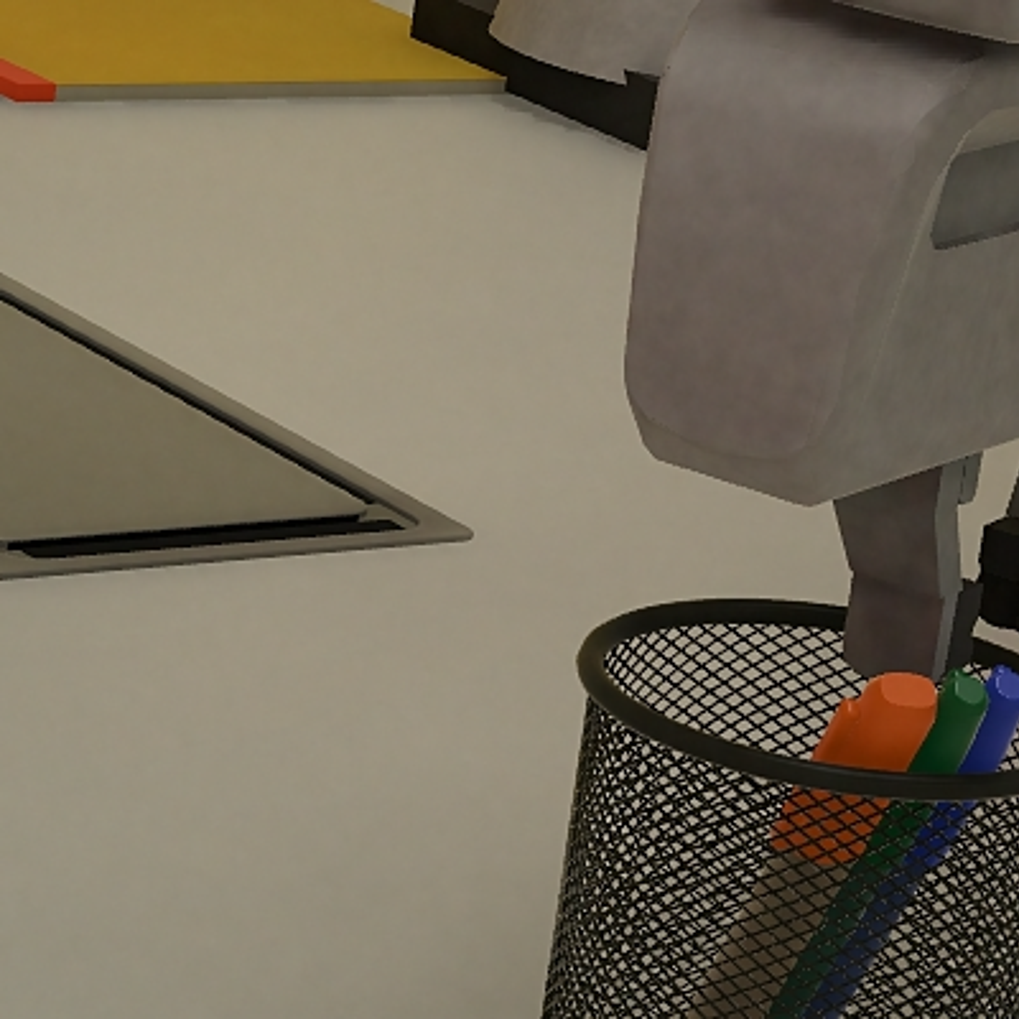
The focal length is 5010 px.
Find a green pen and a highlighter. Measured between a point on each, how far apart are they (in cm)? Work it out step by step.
Green pen: at (954, 714), depth ≈ 79.3 cm
Highlighter: at (862, 722), depth ≈ 79.7 cm
Gap in the image plane ≈ 1.5 cm
Depth gap = 79.7 − 79.3 = 0.4 cm
Distance = √(gap in the image plane² + depth gap²) = √(1.5² + 0.4²) = 1.6 cm
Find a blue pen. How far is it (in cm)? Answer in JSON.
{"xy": [1010, 694], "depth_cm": 79.5}
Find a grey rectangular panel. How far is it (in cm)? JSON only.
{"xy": [62, 441], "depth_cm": 123.8}
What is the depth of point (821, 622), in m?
0.880
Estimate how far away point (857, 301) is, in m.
0.762
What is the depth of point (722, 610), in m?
0.873
